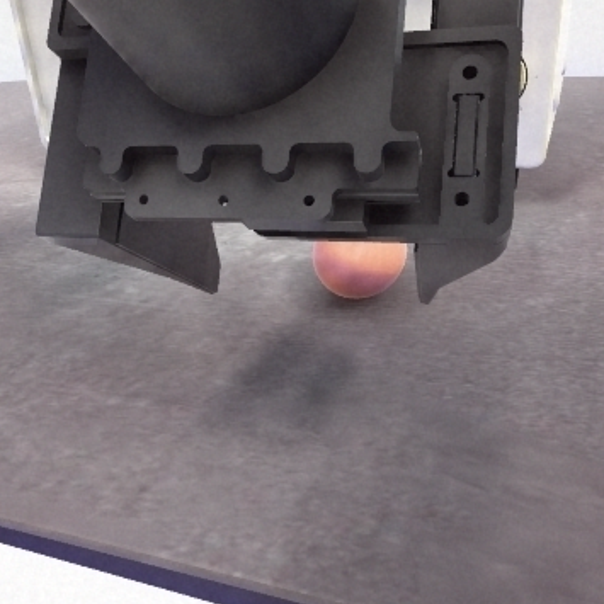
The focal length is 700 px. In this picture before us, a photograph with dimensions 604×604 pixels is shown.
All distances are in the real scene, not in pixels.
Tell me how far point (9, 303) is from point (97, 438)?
0.137m

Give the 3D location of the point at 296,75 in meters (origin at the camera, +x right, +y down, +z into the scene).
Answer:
(-0.001, -0.047, 0.147)

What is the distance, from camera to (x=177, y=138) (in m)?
0.157

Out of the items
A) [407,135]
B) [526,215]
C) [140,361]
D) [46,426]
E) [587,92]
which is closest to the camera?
[407,135]

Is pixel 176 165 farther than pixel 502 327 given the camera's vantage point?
No

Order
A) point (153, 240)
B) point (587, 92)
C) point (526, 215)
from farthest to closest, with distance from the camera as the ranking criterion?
point (587, 92) → point (526, 215) → point (153, 240)

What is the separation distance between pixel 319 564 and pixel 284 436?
0.058 m

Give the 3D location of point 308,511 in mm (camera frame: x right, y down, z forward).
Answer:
(2, 63, 208)

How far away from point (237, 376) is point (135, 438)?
0.050 meters

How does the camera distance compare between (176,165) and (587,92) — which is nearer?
(176,165)

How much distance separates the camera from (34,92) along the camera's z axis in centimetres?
50.6

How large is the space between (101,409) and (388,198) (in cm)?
15.7

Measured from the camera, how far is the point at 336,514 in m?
0.206

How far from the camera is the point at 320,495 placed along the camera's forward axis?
0.700 feet

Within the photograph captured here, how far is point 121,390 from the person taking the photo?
27.2 centimetres

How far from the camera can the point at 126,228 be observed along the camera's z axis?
0.643ft

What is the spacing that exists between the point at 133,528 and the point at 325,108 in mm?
134

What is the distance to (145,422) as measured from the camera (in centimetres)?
25.2

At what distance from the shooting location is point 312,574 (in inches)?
7.34

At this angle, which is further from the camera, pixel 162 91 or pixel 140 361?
pixel 140 361

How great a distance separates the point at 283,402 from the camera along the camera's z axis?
10.20 inches

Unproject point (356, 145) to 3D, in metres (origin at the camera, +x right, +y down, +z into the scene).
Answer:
(0.011, -0.033, 0.147)

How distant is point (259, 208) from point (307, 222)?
0.011 m
